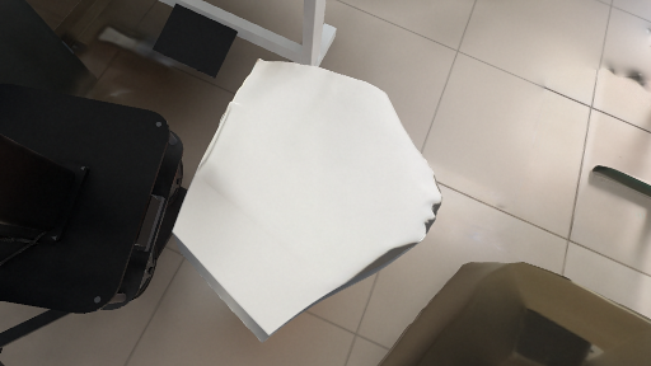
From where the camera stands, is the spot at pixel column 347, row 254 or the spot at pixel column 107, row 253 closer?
the spot at pixel column 347, row 254
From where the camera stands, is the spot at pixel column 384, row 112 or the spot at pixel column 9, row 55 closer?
the spot at pixel column 384, row 112
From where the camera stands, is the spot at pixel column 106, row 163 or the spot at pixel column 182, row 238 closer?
the spot at pixel column 182, row 238
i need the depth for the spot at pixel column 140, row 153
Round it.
~0.80 metres
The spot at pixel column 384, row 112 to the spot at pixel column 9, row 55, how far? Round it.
~1.05 metres
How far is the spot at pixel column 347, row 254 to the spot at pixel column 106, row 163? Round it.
~0.60 metres
